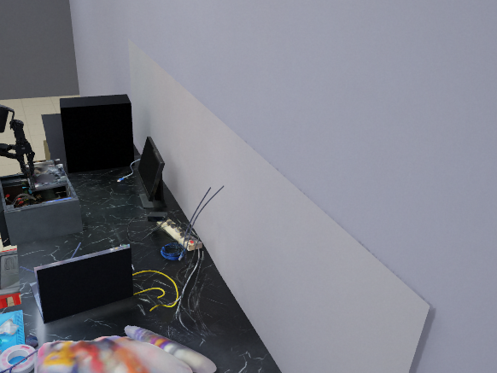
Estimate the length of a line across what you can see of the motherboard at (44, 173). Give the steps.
Actual size ≈ 18.6 cm
Edges: (27, 177), (64, 170)
Size in pixels = √((64 - 27)² + (177 - 170)²) = 38 px
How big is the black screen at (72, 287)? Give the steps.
Actual size ≈ 42.2 cm
Edges: (34, 297), (132, 272)
Size in pixels = √((132 - 34)² + (297 - 272)²) = 101 px
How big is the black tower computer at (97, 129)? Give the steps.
Actual size ≈ 46.2 cm
Edges: (94, 96), (101, 169)
Size in pixels = √((101 - 94)² + (169 - 96)²) = 73 px
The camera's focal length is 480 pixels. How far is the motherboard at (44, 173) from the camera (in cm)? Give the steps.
Depth = focal length × actual size / size in pixels = 480 × 18.6 / 38 = 234.9 cm
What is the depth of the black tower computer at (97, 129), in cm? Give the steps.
Depth = focal length × actual size / size in pixels = 480 × 46.2 / 73 = 303.8 cm
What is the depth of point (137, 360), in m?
1.596
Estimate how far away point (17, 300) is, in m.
2.988
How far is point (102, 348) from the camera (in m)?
1.629
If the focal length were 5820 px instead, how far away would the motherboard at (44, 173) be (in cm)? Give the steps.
Depth = focal length × actual size / size in pixels = 5820 × 18.6 / 38 = 2848.7 cm
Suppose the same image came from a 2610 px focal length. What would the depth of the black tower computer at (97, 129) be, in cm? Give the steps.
Depth = focal length × actual size / size in pixels = 2610 × 46.2 / 73 = 1651.8 cm
